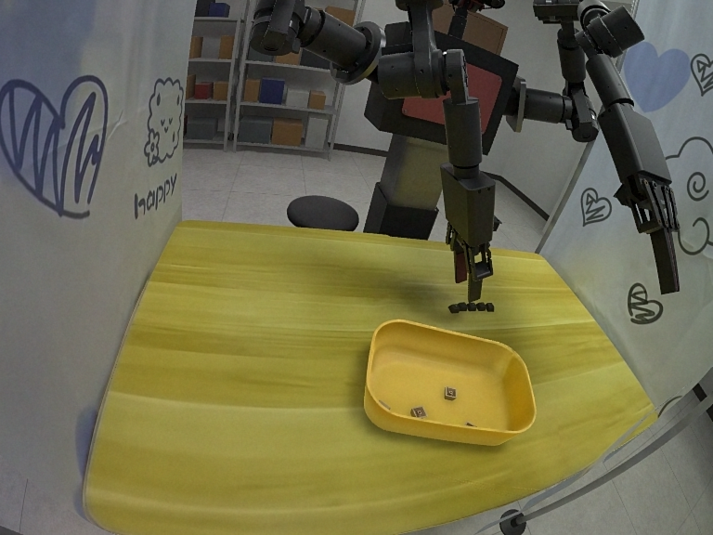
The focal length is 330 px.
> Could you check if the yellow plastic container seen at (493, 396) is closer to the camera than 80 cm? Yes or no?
Yes
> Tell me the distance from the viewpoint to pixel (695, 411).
I'd estimate 38.0 cm.
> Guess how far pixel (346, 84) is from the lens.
It's roughly 65.7 cm from the lens.
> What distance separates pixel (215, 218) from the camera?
Looks like 201.4 cm.
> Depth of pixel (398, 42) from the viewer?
I'd say 59.4 cm.
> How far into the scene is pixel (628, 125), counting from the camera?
It's 26.8 cm away.
